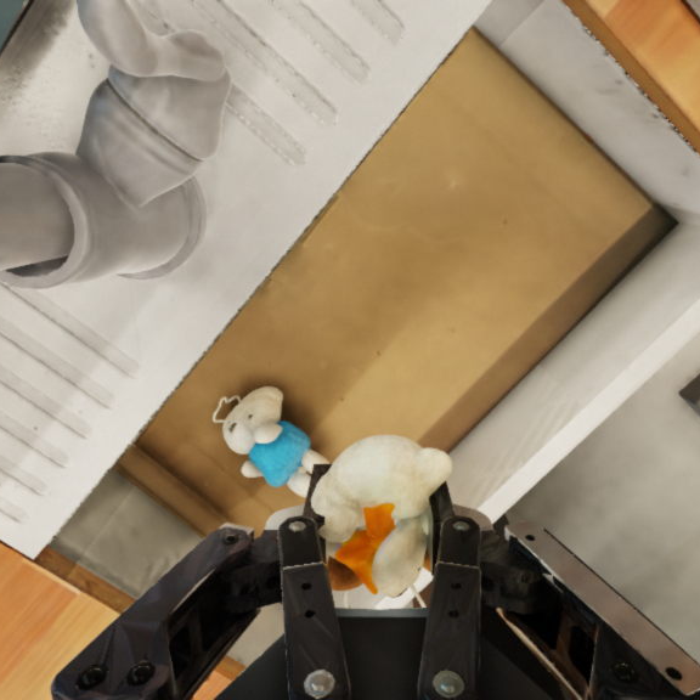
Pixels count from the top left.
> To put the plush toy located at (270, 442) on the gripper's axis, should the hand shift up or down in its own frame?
down
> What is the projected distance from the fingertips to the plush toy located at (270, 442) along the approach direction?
0.093 metres
